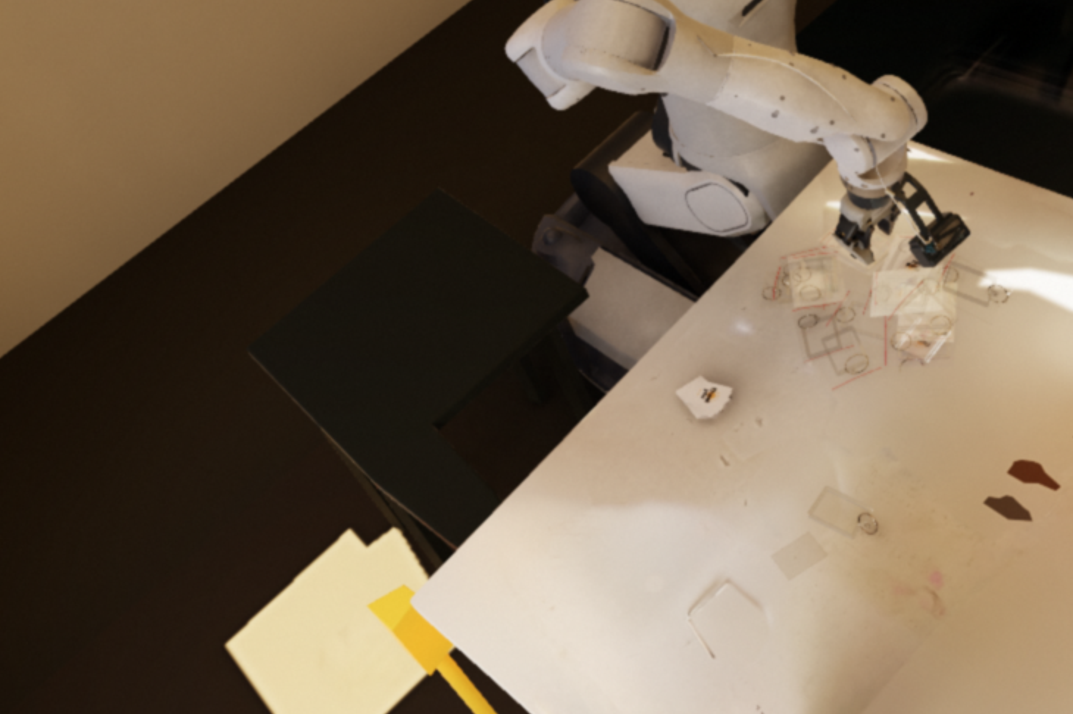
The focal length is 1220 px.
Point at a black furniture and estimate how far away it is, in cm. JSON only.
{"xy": [372, 368], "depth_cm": 198.3}
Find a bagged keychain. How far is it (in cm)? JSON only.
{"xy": [907, 357], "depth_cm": 150.3}
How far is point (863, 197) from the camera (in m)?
1.474
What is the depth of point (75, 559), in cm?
268.0
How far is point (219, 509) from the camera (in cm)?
265.5
